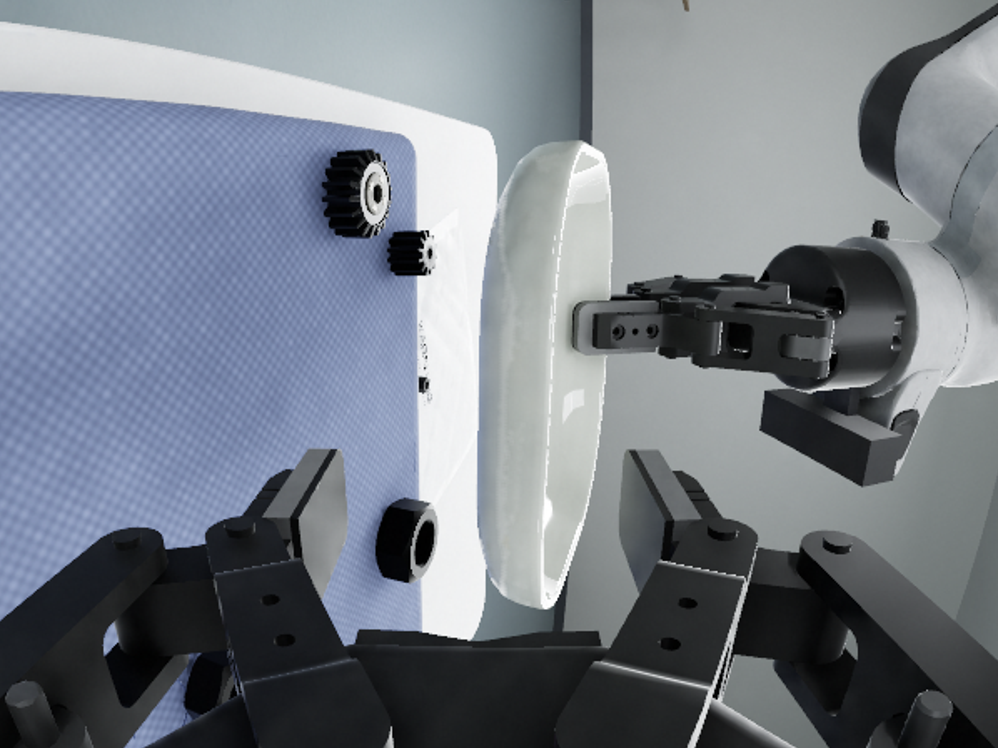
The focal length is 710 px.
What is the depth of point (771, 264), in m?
0.34
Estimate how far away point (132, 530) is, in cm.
10.6
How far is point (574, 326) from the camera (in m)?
0.29
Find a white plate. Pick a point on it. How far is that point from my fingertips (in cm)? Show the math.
Where the fingertips would meet: at (482, 493), depth ≈ 15.3 cm
White plate: at (549, 217), depth ≈ 16.5 cm
Forward = object depth - fingertip depth = 16.5 - 15.3 = 1.2 cm
Right of the fingertips ≈ 1.7 cm
Down from the fingertips ≈ -6.4 cm
Total distance = √(forward² + right² + down²) = √(1.2² + 1.7² + (-6.4)²) = 6.7 cm
